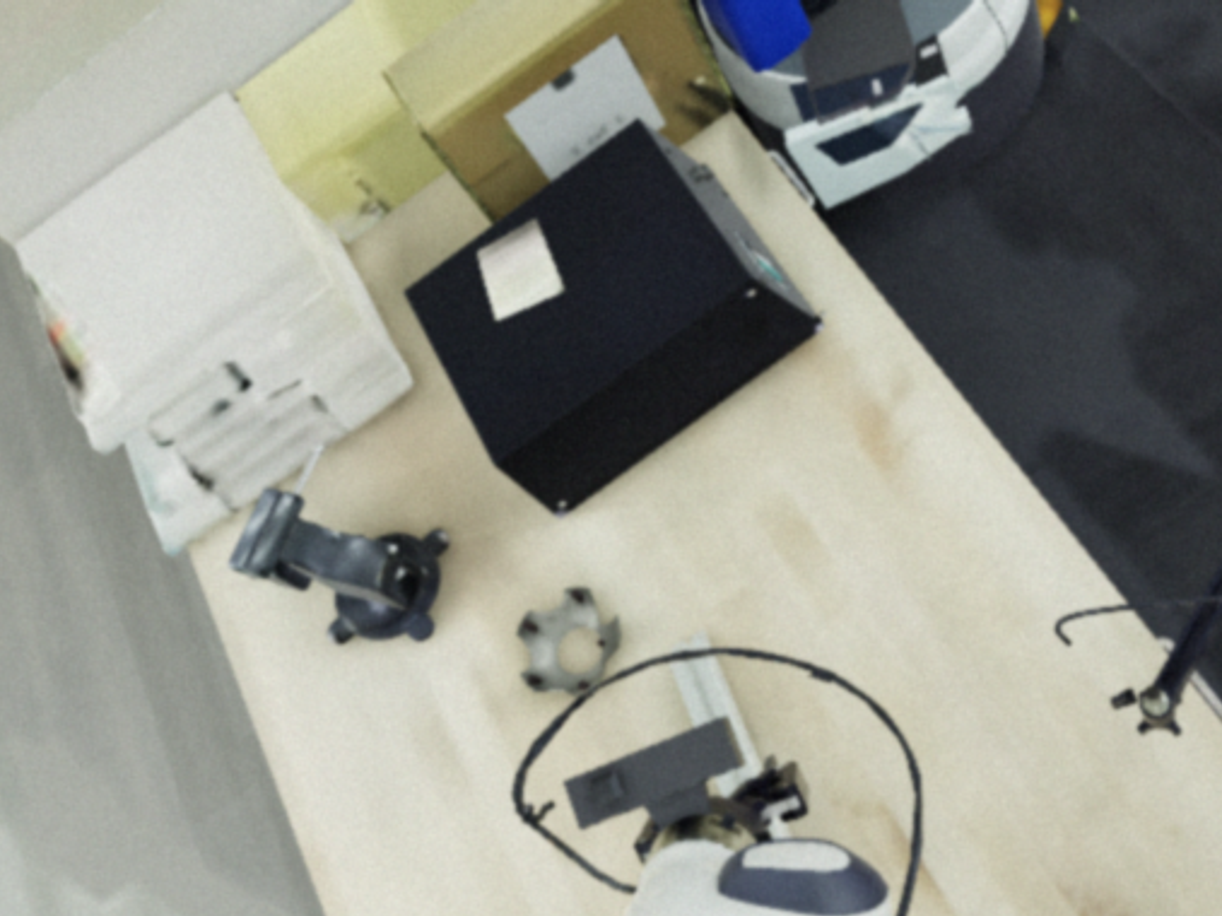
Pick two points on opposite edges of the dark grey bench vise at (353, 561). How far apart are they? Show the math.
Physical size ≈ 21.9 cm
Opposite edges: (260, 495), (433, 619)
Apparent size = sqrt((433 - 260)^2 + (619 - 495)^2) = 213 px
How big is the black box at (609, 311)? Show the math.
Physical size ≈ 35.9 cm
Opposite edges: (468, 416), (742, 214)
Apparent size = sqrt((742 - 468)^2 + (416 - 214)^2) = 340 px
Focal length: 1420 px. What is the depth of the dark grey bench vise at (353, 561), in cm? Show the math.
Distance from the camera = focal length * physical size / apparent size = 1420 * 21.9 / 213 = 146.0 cm
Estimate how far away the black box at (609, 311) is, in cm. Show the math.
Distance from the camera = focal length * physical size / apparent size = 1420 * 35.9 / 340 = 149.9 cm
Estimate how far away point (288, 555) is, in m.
1.435
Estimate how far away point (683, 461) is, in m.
1.480
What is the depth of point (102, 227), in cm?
170.4
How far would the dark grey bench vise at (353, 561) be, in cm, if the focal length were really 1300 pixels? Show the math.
Distance from the camera = focal length * physical size / apparent size = 1300 * 21.9 / 213 = 133.7 cm
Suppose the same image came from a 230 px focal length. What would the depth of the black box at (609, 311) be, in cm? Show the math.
Distance from the camera = focal length * physical size / apparent size = 230 * 35.9 / 340 = 24.3 cm
